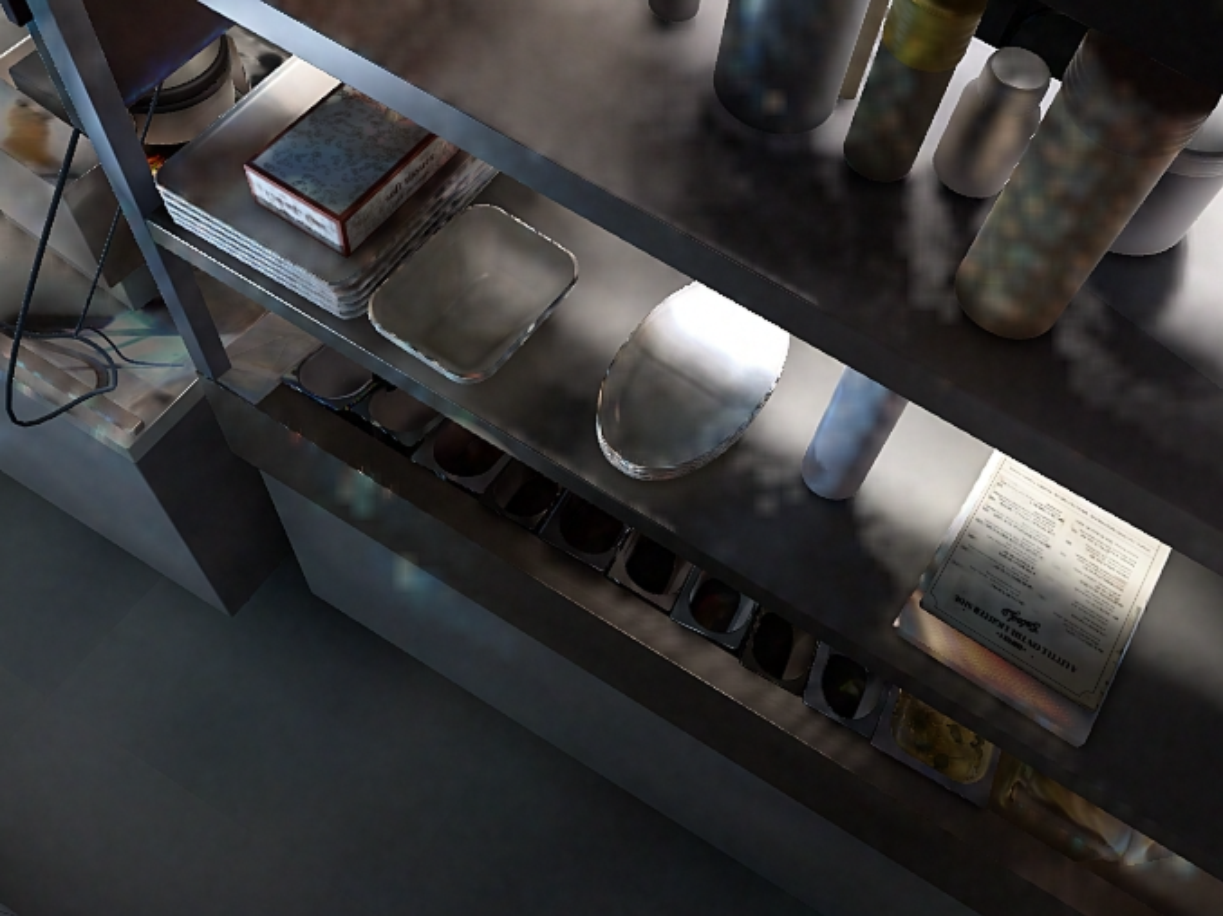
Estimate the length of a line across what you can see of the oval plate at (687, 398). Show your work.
Real size ≈ 15.0 cm
Edges: (619, 349), (747, 421)
Size in pixels = √((747 − 619)² + (421 − 349)²) = 147 px
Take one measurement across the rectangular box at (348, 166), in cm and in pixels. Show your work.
Real size ≈ 12.8 cm
Edges: (300, 115), (393, 213)
Size in pixels = √((393 − 300)² + (213 − 115)²) = 135 px
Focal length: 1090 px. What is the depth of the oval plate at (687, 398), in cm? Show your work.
Depth = focal length × real size / size in pixels = 1090 × 15.0 / 147 = 111.2 cm
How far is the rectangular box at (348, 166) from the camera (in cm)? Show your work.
Depth = focal length × real size / size in pixels = 1090 × 12.8 / 135 = 103.3 cm
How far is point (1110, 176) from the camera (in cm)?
58.7
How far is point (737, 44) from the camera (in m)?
0.724
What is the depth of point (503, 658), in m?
1.760
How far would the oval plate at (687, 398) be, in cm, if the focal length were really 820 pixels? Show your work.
Depth = focal length × real size / size in pixels = 820 × 15.0 / 147 = 83.7 cm
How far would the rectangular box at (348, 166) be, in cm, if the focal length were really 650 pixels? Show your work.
Depth = focal length × real size / size in pixels = 650 × 12.8 / 135 = 61.6 cm
